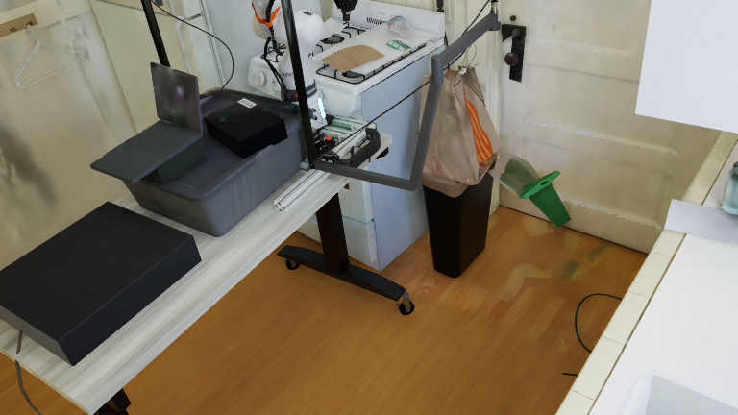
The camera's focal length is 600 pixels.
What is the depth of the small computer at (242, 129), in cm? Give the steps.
Physical span ≈ 18.3 cm
Edges: (218, 141), (274, 114)
Apparent span = √((274 - 218)² + (141 - 114)²) = 62 px
Depth = focal length × physical span / apparent span = 600 × 18.3 / 62 = 177.1 cm
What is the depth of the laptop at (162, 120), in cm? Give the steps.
Physical span ≈ 33.3 cm
Edges: (127, 182), (191, 73)
Apparent span = √((191 - 127)² + (182 - 73)²) = 126 px
Depth = focal length × physical span / apparent span = 600 × 33.3 / 126 = 158.6 cm
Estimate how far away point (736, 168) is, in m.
1.392
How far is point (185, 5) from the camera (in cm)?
225.3
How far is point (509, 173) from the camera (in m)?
2.464
